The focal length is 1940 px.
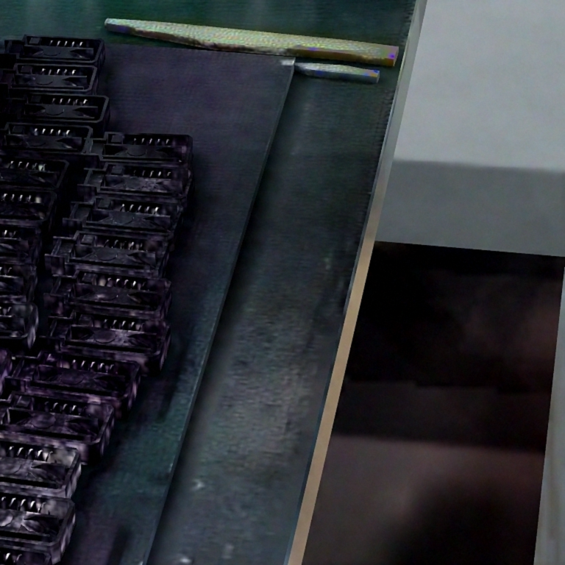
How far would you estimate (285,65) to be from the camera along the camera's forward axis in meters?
0.687

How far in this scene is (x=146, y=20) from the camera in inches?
28.48

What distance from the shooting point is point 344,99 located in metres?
0.677

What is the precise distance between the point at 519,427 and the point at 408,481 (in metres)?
0.079

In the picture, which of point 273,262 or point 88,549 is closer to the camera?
point 88,549

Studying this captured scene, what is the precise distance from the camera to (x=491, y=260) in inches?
48.25

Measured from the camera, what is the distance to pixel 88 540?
49.3cm

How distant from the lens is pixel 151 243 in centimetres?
58.8

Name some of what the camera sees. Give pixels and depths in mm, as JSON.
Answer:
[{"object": "pale stick", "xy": [235, 42], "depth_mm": 702}]

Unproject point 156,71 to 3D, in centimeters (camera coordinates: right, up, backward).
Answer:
(-4.5, 7.4, -68.4)

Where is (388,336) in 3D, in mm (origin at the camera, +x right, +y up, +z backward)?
(64, -32, -1162)

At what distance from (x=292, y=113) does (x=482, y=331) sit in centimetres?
51.8

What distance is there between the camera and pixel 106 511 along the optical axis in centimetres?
50.2

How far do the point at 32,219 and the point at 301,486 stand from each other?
0.455ft

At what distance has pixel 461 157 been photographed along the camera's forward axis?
6.778ft

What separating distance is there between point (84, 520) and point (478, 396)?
639mm

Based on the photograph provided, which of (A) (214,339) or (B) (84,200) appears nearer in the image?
(A) (214,339)

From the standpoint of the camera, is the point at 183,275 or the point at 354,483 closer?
the point at 183,275
